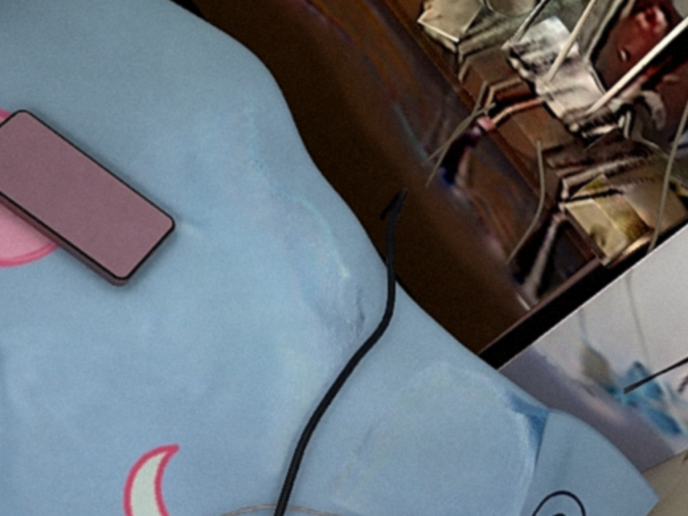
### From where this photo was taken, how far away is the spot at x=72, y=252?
approximately 69.8 cm

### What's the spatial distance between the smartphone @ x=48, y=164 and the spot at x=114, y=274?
approximately 9.5 cm

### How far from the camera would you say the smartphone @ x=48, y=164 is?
approximately 72.0 cm

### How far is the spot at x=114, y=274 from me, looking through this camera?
approximately 69.8 cm

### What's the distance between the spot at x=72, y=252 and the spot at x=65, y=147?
approximately 8.5 cm

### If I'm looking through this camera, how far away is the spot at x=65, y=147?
approximately 73.3 cm

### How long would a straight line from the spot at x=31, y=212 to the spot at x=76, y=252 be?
approximately 4.0 cm

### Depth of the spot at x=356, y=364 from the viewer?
approximately 73.2 cm

